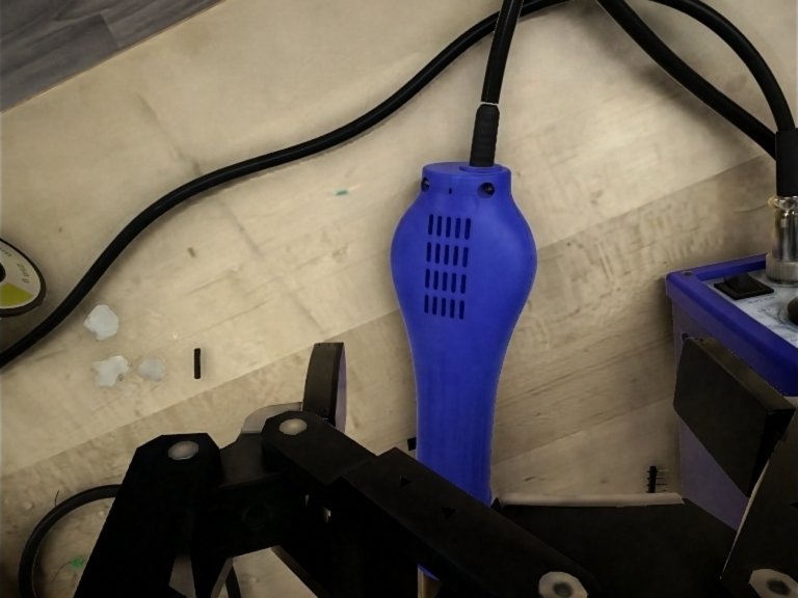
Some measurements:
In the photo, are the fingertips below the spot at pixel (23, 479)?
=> no
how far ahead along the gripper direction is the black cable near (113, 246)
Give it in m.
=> 0.081 meters
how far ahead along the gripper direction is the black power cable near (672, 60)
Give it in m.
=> 0.079 meters
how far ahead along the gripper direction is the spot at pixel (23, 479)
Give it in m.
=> 0.094 meters
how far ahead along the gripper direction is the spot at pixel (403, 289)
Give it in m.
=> 0.068 meters
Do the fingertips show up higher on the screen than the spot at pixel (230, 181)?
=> no
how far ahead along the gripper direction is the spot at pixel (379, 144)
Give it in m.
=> 0.095 meters
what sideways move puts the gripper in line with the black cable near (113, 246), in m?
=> left by 0.138 meters
